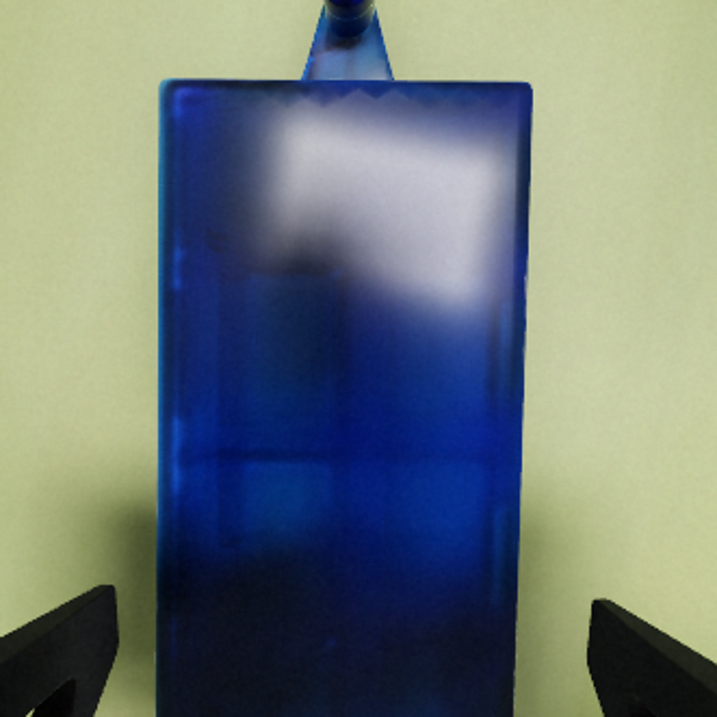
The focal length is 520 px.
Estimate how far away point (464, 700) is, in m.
0.11
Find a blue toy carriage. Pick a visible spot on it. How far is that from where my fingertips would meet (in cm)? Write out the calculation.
Where the fingertips would meet: pixel (351, 620), depth ≈ 9.9 cm
Blue toy carriage: pixel (386, 572), depth ≈ 10.5 cm
Ahead = object depth - fingertip depth = 10.5 - 9.9 = 0.6 cm
Right of the fingertips ≈ 0.7 cm
Down from the fingertips ≈ -0.6 cm
Distance = √(ahead² + right² + down²) = √(0.6² + 0.7² + (-0.6)²) = 1.1 cm
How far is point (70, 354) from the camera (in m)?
0.15
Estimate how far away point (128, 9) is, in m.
0.14
